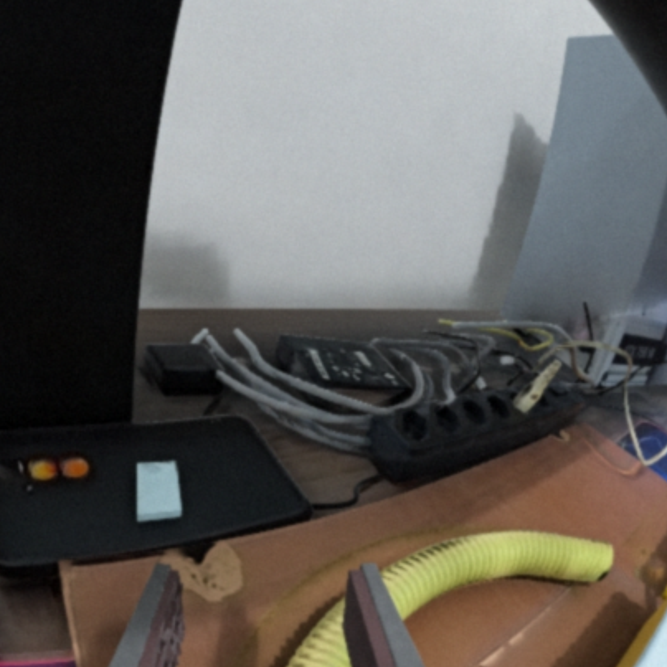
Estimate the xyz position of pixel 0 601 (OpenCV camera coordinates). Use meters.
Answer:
(-0.131, 0.115, 0.124)

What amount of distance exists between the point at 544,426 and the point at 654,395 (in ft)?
1.195

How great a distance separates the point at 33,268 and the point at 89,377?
0.233ft

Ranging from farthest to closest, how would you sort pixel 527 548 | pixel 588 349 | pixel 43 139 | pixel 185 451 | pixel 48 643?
pixel 588 349, pixel 185 451, pixel 527 548, pixel 43 139, pixel 48 643

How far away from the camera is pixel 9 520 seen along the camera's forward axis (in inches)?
5.92

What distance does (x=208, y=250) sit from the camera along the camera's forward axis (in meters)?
0.475

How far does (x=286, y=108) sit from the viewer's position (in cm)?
44.6

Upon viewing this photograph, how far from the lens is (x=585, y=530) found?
24.5cm

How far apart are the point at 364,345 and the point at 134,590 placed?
0.960ft

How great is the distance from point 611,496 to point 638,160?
0.380 meters

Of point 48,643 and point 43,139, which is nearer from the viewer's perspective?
point 48,643

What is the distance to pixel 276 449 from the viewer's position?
280 mm

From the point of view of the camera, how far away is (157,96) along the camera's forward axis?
6.95 inches

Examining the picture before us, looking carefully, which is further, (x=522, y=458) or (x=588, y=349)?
(x=588, y=349)

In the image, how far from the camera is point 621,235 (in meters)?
0.456

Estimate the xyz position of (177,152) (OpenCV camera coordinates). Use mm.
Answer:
(-153, -184, 406)

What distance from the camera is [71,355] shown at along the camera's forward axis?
0.209 m
